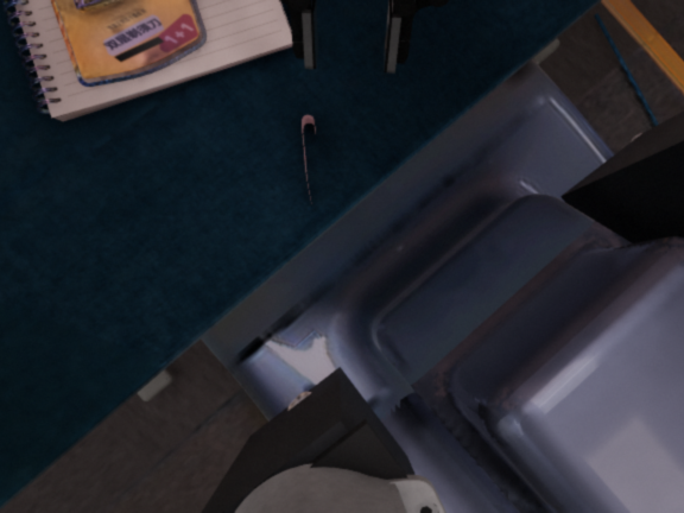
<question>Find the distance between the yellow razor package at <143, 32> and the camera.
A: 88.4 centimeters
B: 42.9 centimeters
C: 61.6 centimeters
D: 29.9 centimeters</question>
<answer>B</answer>
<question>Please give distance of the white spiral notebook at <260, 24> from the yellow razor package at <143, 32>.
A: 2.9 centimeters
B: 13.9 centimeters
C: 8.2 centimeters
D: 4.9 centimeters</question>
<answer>C</answer>
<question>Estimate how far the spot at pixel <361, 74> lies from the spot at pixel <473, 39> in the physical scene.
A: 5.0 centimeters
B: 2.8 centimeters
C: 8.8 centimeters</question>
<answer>C</answer>
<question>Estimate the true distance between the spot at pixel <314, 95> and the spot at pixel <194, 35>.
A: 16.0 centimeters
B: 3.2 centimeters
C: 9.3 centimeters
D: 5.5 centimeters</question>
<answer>C</answer>
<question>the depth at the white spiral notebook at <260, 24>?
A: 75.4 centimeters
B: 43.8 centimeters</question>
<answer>B</answer>
